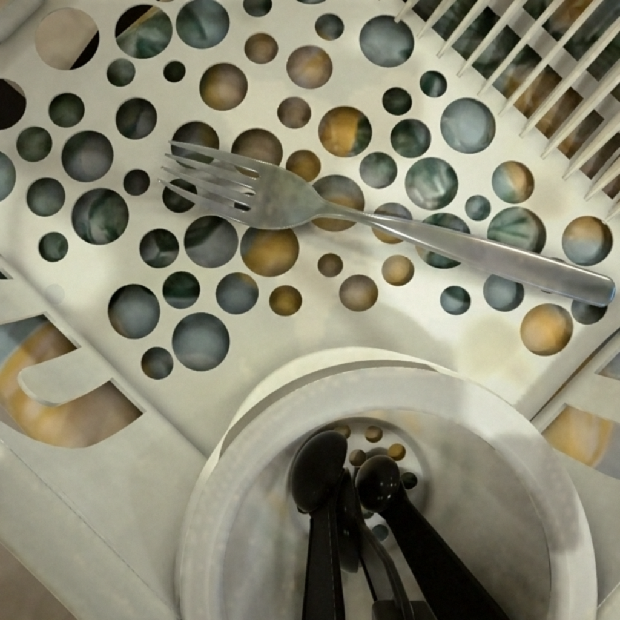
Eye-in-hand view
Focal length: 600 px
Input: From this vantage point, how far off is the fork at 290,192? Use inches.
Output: The depth is 10.5 inches.
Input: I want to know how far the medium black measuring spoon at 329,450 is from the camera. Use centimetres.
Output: The camera is 24.3 centimetres from the medium black measuring spoon at 329,450.
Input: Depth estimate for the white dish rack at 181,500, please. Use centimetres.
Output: Maybe 21.8 centimetres.
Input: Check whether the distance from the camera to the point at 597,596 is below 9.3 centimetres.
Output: No.
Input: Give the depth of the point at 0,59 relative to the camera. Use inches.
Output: It's 10.6 inches away.
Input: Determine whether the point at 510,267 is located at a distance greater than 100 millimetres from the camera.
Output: Yes.
